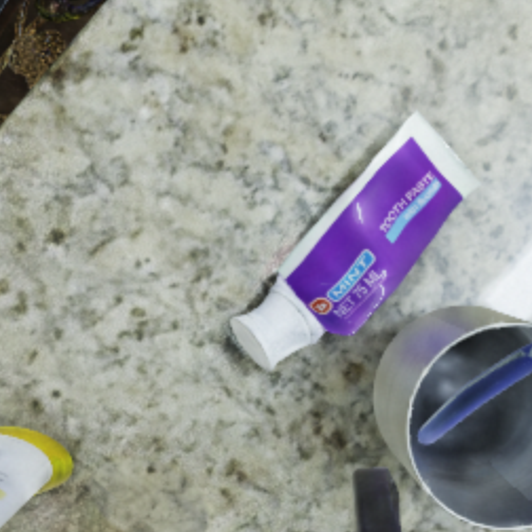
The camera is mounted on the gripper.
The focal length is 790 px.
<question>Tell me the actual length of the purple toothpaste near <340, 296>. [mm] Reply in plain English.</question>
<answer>I'd put the purple toothpaste near <340, 296> at 107 millimetres.</answer>
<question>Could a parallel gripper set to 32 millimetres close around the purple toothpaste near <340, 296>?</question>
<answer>no</answer>
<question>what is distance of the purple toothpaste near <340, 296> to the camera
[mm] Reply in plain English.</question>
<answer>About 382 millimetres from the camera.</answer>
